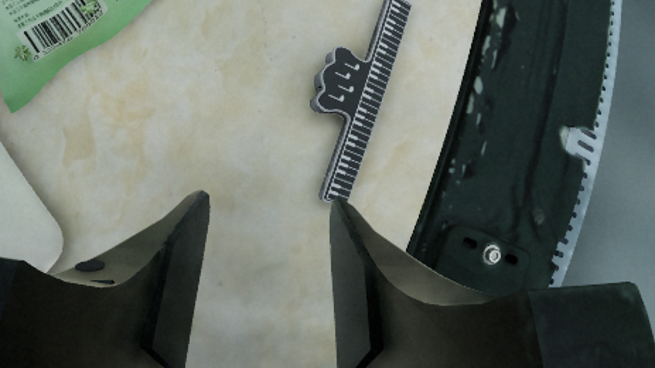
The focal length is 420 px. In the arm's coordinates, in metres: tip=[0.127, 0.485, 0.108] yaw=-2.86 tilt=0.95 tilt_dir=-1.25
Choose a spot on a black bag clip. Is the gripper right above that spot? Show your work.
Black bag clip: pixel (362, 82)
Where the gripper would land: (283, 183)
Error right in the image ≈ 0.048 m
Error up in the image ≈ 0.067 m
Image right, in the arm's axes = (cos(yaw), sin(yaw)) = (cos(-2.86), sin(-2.86)) = (-0.961, -0.278)
Image up, in the arm's axes = (-sin(yaw), cos(yaw)) = (0.278, -0.961)
Move = error right × image right + error up × image up = 0.048 × (-0.961, -0.278) + 0.067 × (0.278, -0.961) = (-0.028, -0.078) m
Target = tip + move = (0.127, 0.485) + (-0.028, -0.078) = (0.099, 0.407) m
Distance to move = √((-0.028)² + (-0.078)²) = 0.083 m
Lined up (within 0.02 m)? 0.083 ≥ 0.02, so no
